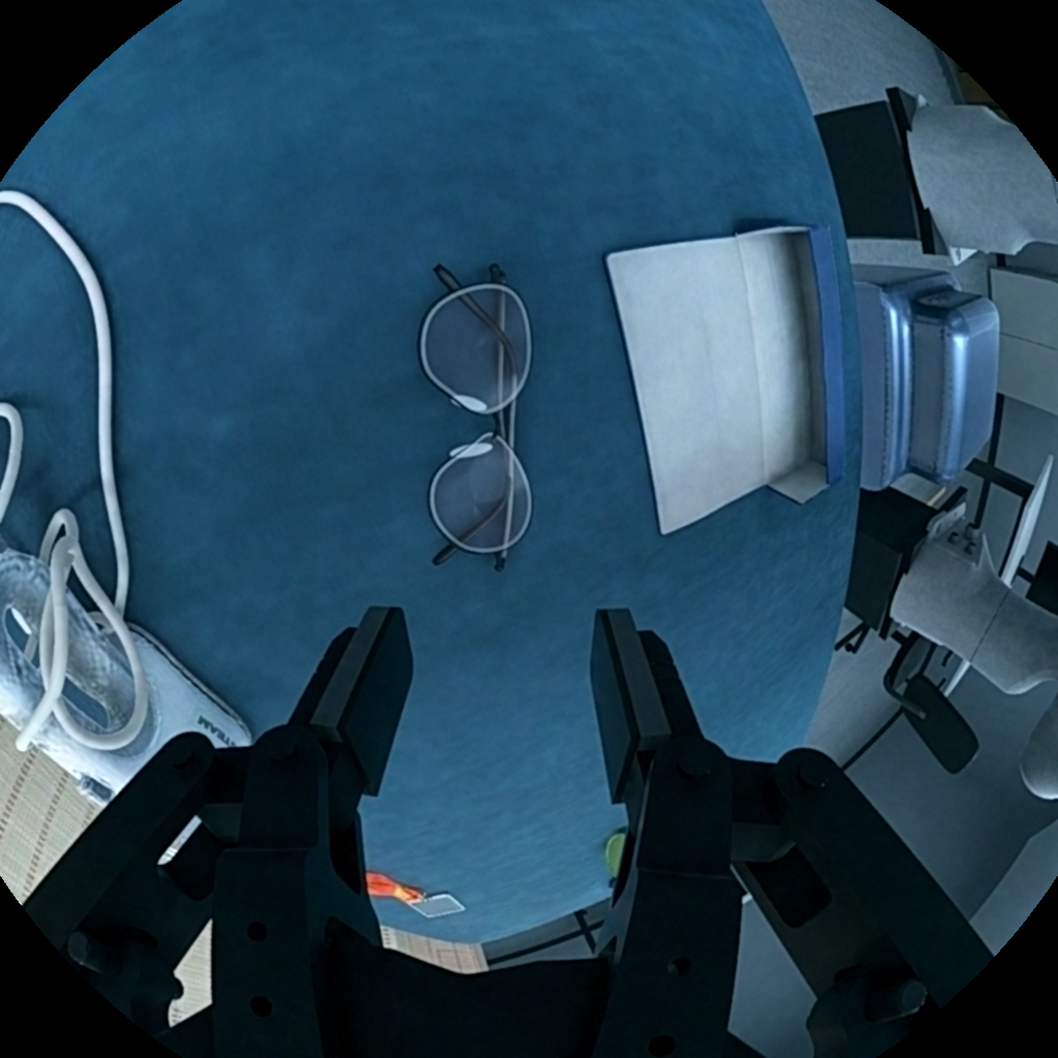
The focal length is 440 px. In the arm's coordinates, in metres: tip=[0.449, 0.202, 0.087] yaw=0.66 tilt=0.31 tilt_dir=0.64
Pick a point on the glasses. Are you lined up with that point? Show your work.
Glasses: at (474, 472)
Going straight down, the gripper lands at: (435, 487)
Offset right in the picture ≈ 0.016 m
Offset up in the picture ≈ 0.008 m
Picture right, in the arm's axes = (cos(yaw), sin(yaw)) = (cos(0.66), sin(0.66)) = (0.790, 0.613)
Picture up, in the arm's axes = (-sin(yaw), cos(yaw)) = (-0.613, 0.790)
Move = offset right · picture right + offset up · picture up = 0.016 · (0.790, 0.613) + 0.008 · (-0.613, 0.790) = (0.008, 0.016) m
Target = tip + move = (0.449, 0.202) + (0.008, 0.016) = (0.457, 0.218) m
Length of the move = √(0.008² + 0.016²) = 0.018 m
Lined up (within 0.02 m)? 0.018 < 0.02, so yes
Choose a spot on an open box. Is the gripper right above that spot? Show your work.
Open box: at (760, 324)
Going straight down, the gripper lands at: (435, 487)
Offset right in the picture ≈ 0.182 m
Offset up in the picture ≈ 0.080 m
Picture right, in the arm's axes = (cos(yaw), sin(yaw)) = (cos(0.66), sin(0.66)) = (0.790, 0.613)
Picture up, in the arm's axes = (-sin(yaw), cos(yaw)) = (-0.613, 0.790)
Move = offset right · picture right + offset up · picture up = 0.182 · (0.790, 0.613) + 0.080 · (-0.613, 0.790) = (0.095, 0.175) m
Target = tip + move = (0.449, 0.202) + (0.095, 0.175) = (0.544, 0.377) m
Length of the move = √(0.095² + 0.175²) = 0.199 m
Lined up (within 0.02 m)? 0.199 ≥ 0.02, so no
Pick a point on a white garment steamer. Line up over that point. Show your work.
White garment steamer: at (111, 618)
Going straight down, the gripper lands at: (435, 487)
Offset right in the picture ≈ -0.158 m
Offset up in the picture ≈ -0.022 m
Picture right, in the arm's axes = (cos(yaw), sin(yaw)) = (cos(0.66), sin(0.66)) = (0.790, 0.613)
Picture up, in the arm's axes = (-sin(yaw), cos(yaw)) = (-0.613, 0.790)
Move = offset right · picture right + offset up · picture up = -0.158 · (0.790, 0.613) + (-0.022) · (-0.613, 0.790) = (-0.111, -0.114) m
Target = tip + move = (0.449, 0.202) + (-0.111, -0.114) = (0.338, 0.088) m
Length of the move = √((-0.111)² + (-0.114)²) = 0.159 m
Lined up before the move (within 0.02 m)? 0.159 ≥ 0.02, so no
